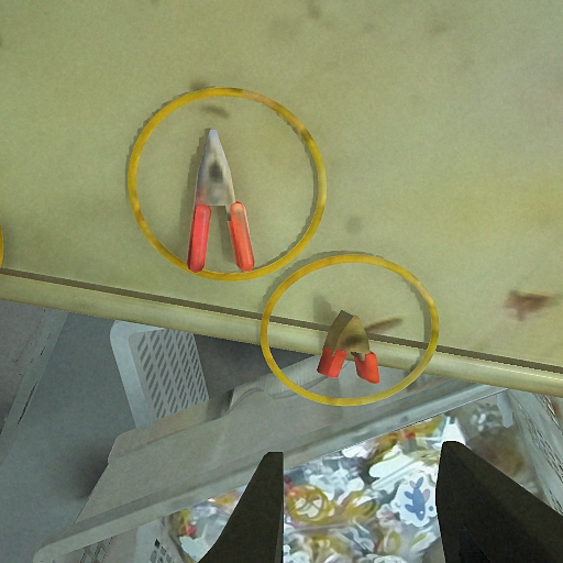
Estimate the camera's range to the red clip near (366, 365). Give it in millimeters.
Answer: The red clip near (366, 365) sits about 160 mm away.
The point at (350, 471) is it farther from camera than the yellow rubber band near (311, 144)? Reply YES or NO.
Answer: YES
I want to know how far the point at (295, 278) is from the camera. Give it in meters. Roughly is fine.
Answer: About 0.15 m from the camera.
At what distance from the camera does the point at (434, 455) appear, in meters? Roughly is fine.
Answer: It's roughly 0.68 m from the lens.
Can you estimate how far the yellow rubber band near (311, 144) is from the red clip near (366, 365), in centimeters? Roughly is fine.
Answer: Looks like 6 cm.
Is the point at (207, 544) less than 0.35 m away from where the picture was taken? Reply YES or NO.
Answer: NO
